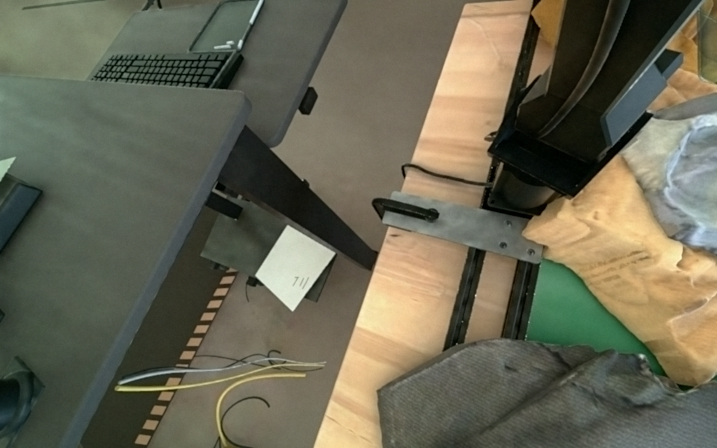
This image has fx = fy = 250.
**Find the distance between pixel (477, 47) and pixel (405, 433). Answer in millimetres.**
Around 567 millimeters

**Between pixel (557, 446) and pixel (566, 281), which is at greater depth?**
Pixel (566, 281)

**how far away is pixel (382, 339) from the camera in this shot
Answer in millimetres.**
Around 331 millimeters

